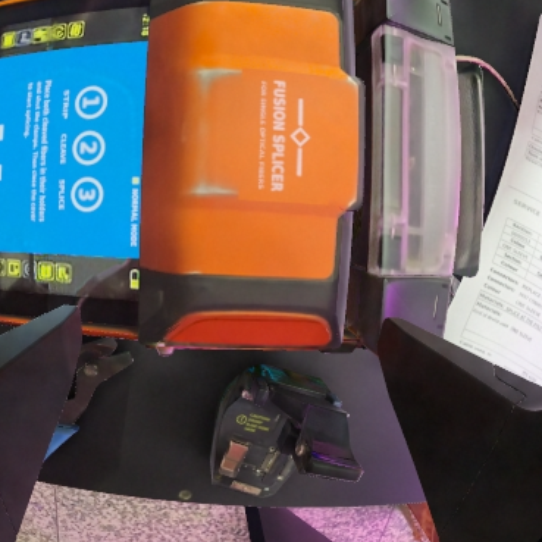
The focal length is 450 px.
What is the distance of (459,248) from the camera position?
0.161 meters

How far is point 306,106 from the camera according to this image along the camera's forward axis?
11.8 centimetres

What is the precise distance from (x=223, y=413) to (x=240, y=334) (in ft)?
0.366

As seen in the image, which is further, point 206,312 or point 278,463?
point 278,463

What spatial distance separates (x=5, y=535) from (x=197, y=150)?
10.3 centimetres

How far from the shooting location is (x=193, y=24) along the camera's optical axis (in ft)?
0.370

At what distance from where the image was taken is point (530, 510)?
2.32 inches

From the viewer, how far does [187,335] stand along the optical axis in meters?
0.131

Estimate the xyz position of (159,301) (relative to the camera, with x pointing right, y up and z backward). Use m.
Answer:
(-0.033, -0.009, -0.129)

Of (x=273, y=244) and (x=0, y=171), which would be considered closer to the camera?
(x=273, y=244)

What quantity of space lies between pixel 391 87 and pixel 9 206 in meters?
0.141

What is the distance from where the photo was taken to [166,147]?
12.2cm

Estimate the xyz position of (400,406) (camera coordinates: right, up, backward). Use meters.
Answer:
(0.032, -0.032, -0.103)

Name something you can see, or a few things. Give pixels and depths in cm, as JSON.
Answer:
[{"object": "orange fusion splicer", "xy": [77, 115], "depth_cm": 14.3}, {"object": "black fiber cleaver", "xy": [253, 448], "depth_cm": 23.4}]

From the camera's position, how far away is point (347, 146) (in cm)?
12.2

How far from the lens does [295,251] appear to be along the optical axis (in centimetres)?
12.5

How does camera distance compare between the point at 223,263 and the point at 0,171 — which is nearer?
the point at 223,263

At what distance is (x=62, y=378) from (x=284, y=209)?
0.072 metres
